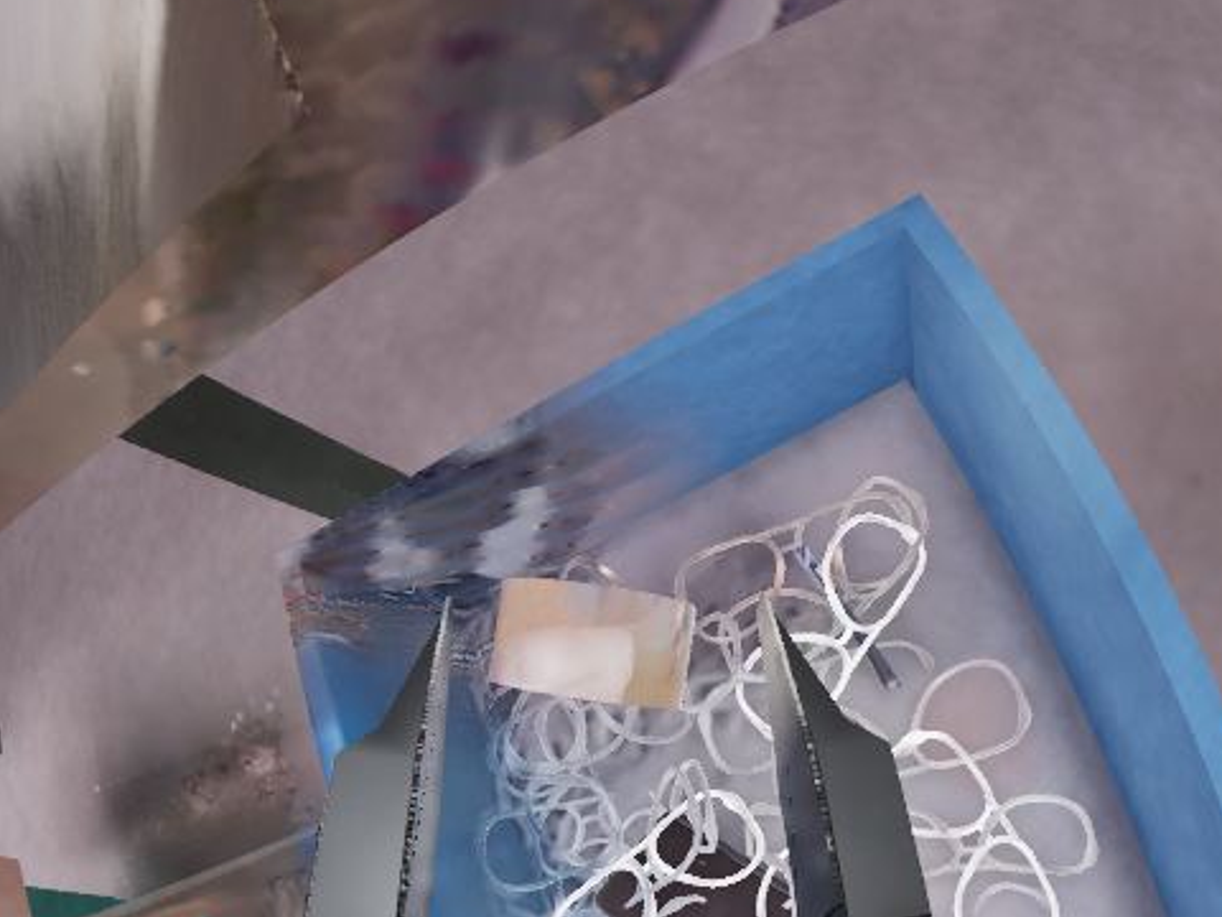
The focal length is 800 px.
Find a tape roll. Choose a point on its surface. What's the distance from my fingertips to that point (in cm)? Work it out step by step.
Where the fingertips would meet: pixel (607, 605), depth: about 13.1 cm
Tape roll: pixel (535, 612), depth: about 37.5 cm
Ahead = object depth - fingertip depth = 37.5 - 13.1 = 24.4 cm
Right of the fingertips: about -2.2 cm
Down from the fingertips: about 5.2 cm
Straight-line distance = sqrt(ahead^2 + right^2 + down^2) = sqrt(24.4^2 + (-2.2)^2 + 5.2^2) = 25.0 cm
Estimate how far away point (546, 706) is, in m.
0.459
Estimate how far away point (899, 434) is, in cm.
47.7
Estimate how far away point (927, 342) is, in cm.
42.7
